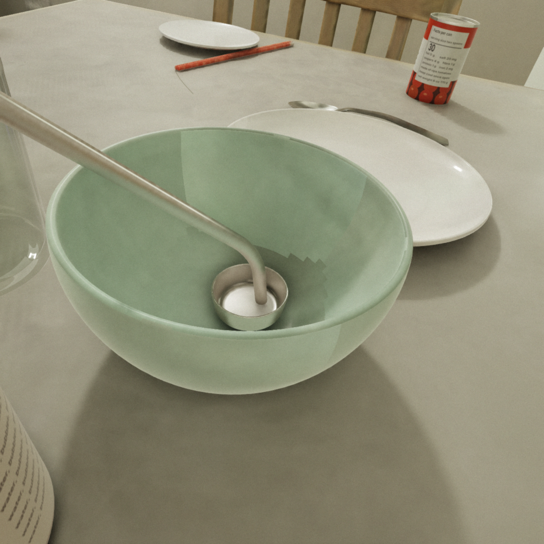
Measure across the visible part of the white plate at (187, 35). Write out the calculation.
Real span ≈ 13.7 cm
Edge pixels: (158, 29), (259, 40)
Apparent span = √((259 − 158)² + (40 − 29)²) = 102 px
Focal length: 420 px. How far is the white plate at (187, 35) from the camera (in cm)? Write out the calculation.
Distance = focal length × real span ÷ apparent span = 420 × 13.7 ÷ 102 = 56.4 cm
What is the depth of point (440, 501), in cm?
15.7
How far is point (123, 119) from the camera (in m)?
0.368
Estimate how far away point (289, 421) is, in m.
0.173
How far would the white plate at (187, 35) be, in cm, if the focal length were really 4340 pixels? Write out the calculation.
Distance = focal length × real span ÷ apparent span = 4340 × 13.7 ÷ 102 = 582.9 cm
